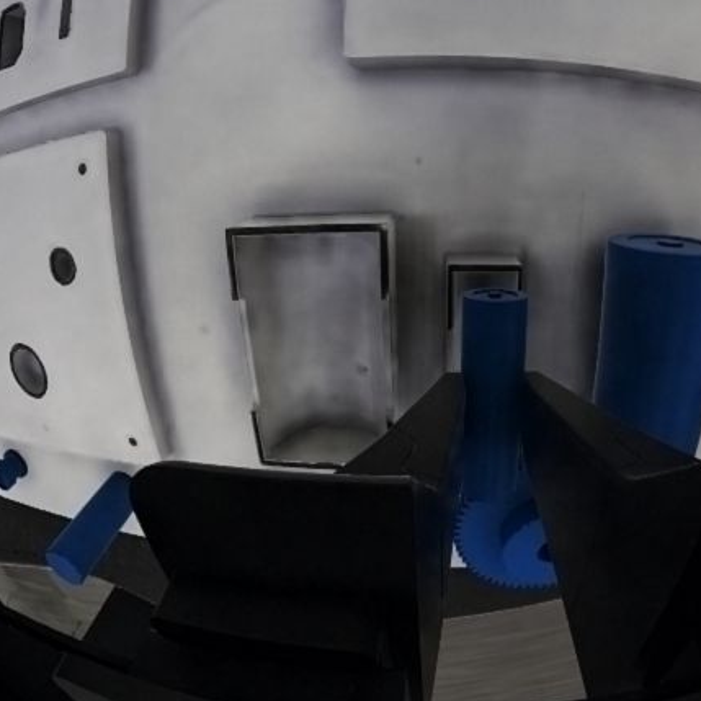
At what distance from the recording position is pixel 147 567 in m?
0.21

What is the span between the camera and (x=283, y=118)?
114 millimetres

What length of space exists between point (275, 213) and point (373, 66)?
0.153 feet

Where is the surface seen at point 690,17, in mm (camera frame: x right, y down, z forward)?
(79, -81, 72)

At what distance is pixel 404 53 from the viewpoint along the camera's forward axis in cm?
9.1

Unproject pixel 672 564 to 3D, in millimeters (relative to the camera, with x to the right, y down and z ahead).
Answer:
(34, 25, 40)

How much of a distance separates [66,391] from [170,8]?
5.08 inches

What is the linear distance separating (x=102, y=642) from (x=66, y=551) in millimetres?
307

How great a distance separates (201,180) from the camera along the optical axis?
0.407ft

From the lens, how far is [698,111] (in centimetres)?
9.2

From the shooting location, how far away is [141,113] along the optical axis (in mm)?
119

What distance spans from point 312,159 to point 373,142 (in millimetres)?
16

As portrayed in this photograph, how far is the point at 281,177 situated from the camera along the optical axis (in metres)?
0.12

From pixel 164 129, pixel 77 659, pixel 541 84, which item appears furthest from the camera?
pixel 164 129

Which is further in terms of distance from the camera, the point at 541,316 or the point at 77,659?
the point at 541,316

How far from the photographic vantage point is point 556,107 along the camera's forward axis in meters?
0.10

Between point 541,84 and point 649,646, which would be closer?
point 649,646
